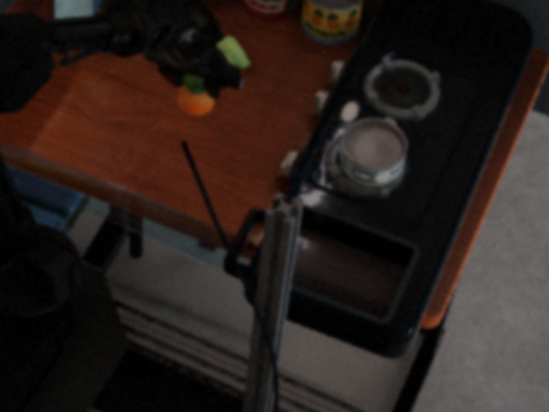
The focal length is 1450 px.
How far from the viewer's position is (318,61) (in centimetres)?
164.5

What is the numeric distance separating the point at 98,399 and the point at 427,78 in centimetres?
50.4

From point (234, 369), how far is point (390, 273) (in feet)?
0.671

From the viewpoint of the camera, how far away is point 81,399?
4.293 ft

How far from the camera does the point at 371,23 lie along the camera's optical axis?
163.6 centimetres

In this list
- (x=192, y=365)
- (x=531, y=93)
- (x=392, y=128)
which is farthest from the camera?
(x=531, y=93)

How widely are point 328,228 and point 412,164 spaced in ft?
0.383

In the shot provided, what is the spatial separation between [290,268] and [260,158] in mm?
515

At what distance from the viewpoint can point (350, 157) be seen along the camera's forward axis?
1.477 metres

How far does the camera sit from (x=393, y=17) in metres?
1.632

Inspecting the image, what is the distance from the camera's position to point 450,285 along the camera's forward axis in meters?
1.479

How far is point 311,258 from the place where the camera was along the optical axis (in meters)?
1.470

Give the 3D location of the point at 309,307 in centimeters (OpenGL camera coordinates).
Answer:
(3.4, -9.9, -140.8)

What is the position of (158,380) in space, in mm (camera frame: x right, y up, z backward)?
(-112, -170, -1396)

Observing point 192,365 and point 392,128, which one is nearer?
point 192,365

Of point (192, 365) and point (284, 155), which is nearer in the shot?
point (192, 365)

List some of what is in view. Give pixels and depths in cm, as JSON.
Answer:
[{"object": "yellow pineapple can", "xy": [322, 4], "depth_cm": 162.9}, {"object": "black toy stove", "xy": [382, 269], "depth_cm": 146.9}]

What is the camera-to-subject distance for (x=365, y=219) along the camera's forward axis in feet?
4.813
